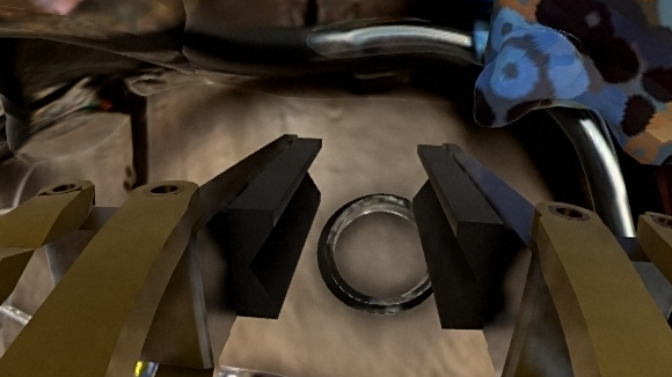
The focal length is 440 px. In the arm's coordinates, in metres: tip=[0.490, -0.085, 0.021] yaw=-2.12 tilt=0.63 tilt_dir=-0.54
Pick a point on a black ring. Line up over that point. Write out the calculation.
Black ring: pixel (363, 305)
Spot straight below the gripper: (365, 234)
Offset right in the picture ~ 0.000 m
Offset up in the picture ~ -0.035 m
Picture right, in the arm's axes = (cos(yaw), sin(yaw)) = (cos(-2.12), sin(-2.12)) = (-0.522, -0.853)
Picture up, in the arm's axes = (-sin(yaw), cos(yaw)) = (0.853, -0.522)
Move = offset right * picture right + offset up * picture up = 0.000 * (-0.522, -0.853) + (-0.035) * (0.853, -0.522) = (-0.030, 0.018) m
New position = tip + move = (0.490, -0.085) + (-0.030, 0.018) = (0.460, -0.067) m
Distance to move = sqrt((-0.030)**2 + 0.018**2) = 0.035 m
Lined up before moving (within 0.02 m)? 0.035 >= 0.02, so no
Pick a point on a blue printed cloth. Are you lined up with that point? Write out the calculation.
Blue printed cloth: pixel (577, 34)
Spot straight below the gripper: (365, 234)
Offset right in the picture ~ 0.097 m
Offset up in the picture ~ 0.094 m
Picture right, in the arm's axes = (cos(yaw), sin(yaw)) = (cos(-2.12), sin(-2.12)) = (-0.522, -0.853)
Picture up, in the arm's axes = (-sin(yaw), cos(yaw)) = (0.853, -0.522)
Move = offset right * picture right + offset up * picture up = 0.097 * (-0.522, -0.853) + 0.094 * (0.853, -0.522) = (0.030, -0.132) m
New position = tip + move = (0.490, -0.085) + (0.030, -0.132) = (0.520, -0.217) m
Distance to move = sqrt(0.030**2 + (-0.132)**2) = 0.135 m
Lined up (within 0.02 m)? 0.135 >= 0.02, so no
